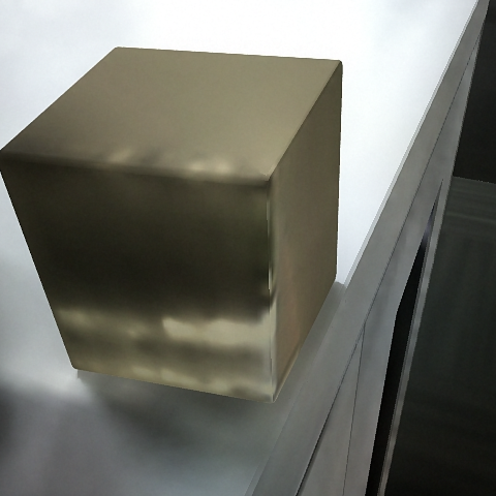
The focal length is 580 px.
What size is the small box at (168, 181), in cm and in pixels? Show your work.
True size ≈ 8.9 cm
Edges: (157, 383), (176, 49)
Size in the image = sqrt((176 - 157)^2 + (383 - 49)^2) = 335 px
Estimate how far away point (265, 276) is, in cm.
12.8
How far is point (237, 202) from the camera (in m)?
0.12
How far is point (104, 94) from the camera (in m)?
0.14
